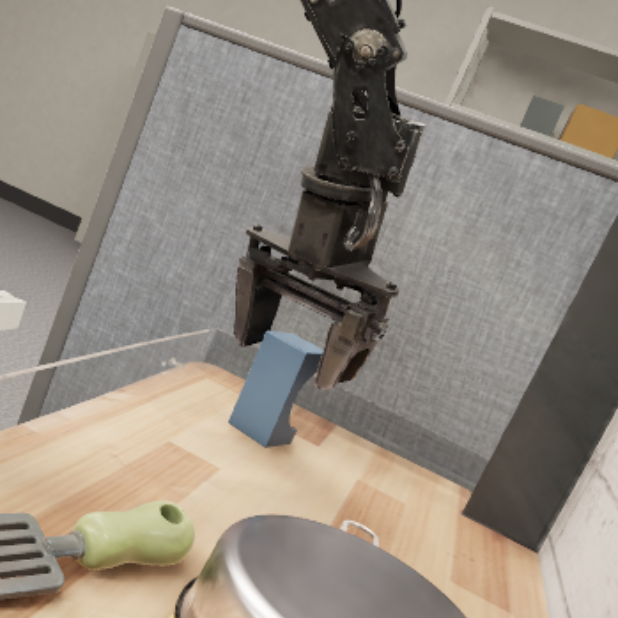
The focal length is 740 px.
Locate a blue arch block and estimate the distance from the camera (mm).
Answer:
[277,378], 424 mm

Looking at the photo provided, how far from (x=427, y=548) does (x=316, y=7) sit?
0.889 feet

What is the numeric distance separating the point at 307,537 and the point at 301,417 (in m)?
0.27

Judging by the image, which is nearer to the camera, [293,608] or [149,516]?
[293,608]

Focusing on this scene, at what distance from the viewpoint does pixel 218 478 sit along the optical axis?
0.36 m

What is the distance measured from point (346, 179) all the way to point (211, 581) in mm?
221

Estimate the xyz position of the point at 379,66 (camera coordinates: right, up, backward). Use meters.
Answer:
(0.031, 0.111, -0.351)

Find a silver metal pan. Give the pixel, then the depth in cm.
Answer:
(291, 608), 20.1 cm

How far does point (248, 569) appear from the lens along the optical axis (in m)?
0.21

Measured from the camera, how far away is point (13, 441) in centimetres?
30.2

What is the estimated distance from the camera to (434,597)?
0.25m

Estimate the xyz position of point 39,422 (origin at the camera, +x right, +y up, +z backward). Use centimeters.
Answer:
(-12.4, -5.3, -33.1)

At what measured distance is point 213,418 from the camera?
0.44 metres

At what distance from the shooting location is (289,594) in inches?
8.18

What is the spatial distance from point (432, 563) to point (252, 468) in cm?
10.1

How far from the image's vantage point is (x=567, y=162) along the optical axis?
529mm

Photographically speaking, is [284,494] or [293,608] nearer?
[293,608]

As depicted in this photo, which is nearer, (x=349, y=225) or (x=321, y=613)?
(x=321, y=613)

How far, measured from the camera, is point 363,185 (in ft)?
1.23
